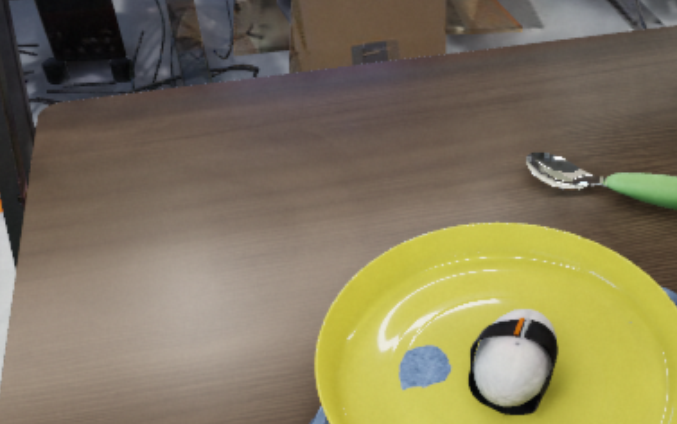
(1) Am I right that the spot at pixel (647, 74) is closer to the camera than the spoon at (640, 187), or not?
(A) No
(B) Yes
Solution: A
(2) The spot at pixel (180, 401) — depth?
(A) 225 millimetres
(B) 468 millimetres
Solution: B
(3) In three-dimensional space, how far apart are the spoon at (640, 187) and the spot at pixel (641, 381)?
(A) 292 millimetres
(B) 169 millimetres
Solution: B
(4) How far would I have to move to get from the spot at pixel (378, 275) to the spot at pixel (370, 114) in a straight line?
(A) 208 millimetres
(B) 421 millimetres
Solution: A
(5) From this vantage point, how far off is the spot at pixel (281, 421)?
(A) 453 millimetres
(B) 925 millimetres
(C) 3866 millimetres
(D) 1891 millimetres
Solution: A
